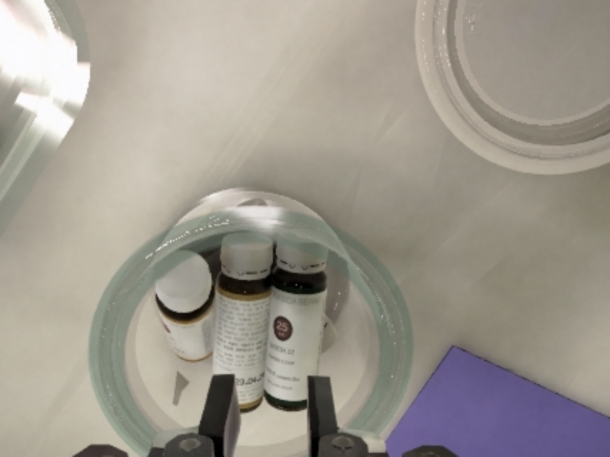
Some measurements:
Give me the range from the camera to the point at [76, 424]. (in cm) -> 32.7 cm.
Q: distance between the white bottle near [247, 302] and the point at [35, 190] (cm)? -> 11.3 cm.
camera to the point at [35, 190] distance pls
(in cm) -> 28.3 cm.
Relative to the camera, is the white bottle near [247, 302] farther off than the point at [12, 402]? Return a boolean. -> False
checking depth order, the point at [56, 173] or the point at [582, 314] nearer the camera? -> The point at [56, 173].
How far is the point at [313, 190] from me, looking through this camera (cm)? -> 29.5 cm.
Judging from the image, how far is the point at [76, 424] from the point at [582, 314] (cm)? -> 27.0 cm.
